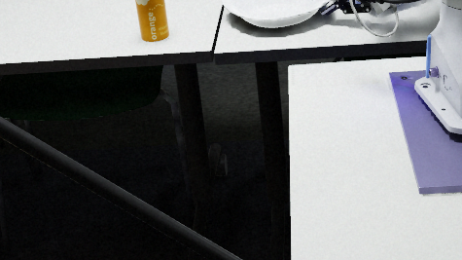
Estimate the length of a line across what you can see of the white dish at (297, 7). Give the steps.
Physical size ≈ 21.6 cm
Edge pixels: (222, 3), (327, 3)
Size in pixels = 327 - 222 = 105 px
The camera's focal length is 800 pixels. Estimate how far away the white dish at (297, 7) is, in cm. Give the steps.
Depth = focal length · physical size / size in pixels = 800 · 21.6 / 105 = 164.6 cm
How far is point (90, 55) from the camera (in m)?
1.546
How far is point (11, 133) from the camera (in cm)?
71.2
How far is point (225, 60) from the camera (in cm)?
151.5
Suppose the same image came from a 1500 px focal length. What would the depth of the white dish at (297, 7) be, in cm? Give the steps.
Depth = focal length · physical size / size in pixels = 1500 · 21.6 / 105 = 308.6 cm
